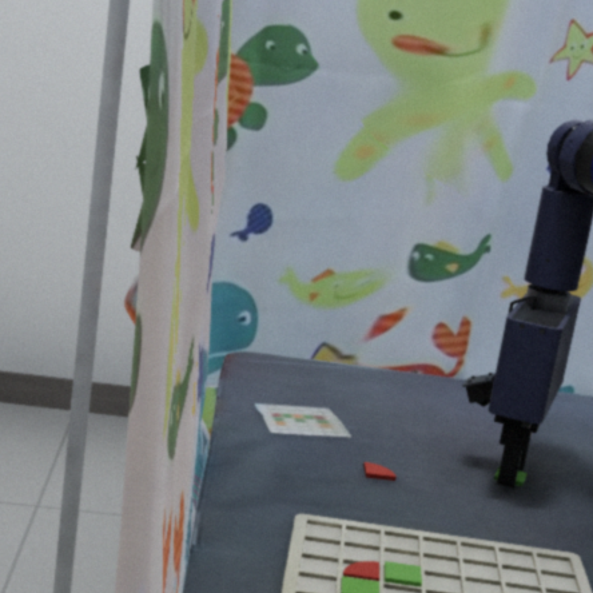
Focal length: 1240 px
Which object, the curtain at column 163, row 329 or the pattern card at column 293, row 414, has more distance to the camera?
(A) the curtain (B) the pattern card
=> (B) the pattern card
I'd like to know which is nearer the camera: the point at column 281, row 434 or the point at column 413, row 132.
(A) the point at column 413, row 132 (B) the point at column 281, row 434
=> (B) the point at column 281, row 434
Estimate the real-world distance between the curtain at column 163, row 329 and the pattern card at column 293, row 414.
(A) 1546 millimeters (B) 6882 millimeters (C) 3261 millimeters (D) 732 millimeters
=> (D) 732 millimeters
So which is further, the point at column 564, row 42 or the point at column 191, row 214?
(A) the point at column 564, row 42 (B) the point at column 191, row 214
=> (A) the point at column 564, row 42
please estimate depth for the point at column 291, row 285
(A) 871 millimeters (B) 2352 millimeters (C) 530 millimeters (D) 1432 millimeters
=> (D) 1432 millimeters
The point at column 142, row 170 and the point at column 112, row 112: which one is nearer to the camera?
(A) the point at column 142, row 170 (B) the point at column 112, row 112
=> (A) the point at column 142, row 170
